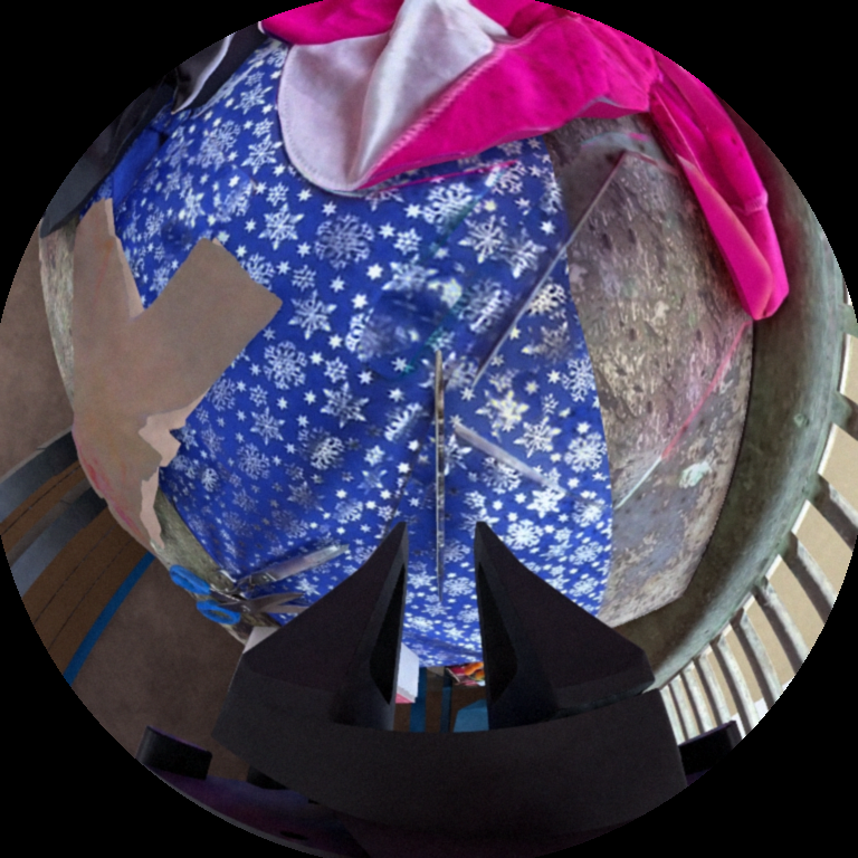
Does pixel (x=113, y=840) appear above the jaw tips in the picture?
no
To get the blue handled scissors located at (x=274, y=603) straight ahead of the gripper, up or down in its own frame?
down
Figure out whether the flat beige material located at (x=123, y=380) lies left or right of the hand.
left
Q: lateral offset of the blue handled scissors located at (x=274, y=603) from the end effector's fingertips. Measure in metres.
0.143 metres left
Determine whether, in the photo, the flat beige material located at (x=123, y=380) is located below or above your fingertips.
above
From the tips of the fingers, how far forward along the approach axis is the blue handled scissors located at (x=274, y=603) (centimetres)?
4.4 centimetres
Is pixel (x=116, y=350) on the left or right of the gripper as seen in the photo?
left
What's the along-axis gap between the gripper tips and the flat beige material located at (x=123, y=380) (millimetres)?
40 millimetres
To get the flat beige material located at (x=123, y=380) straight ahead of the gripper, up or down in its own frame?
up
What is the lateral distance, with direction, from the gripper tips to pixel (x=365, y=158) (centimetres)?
3.3 centimetres left
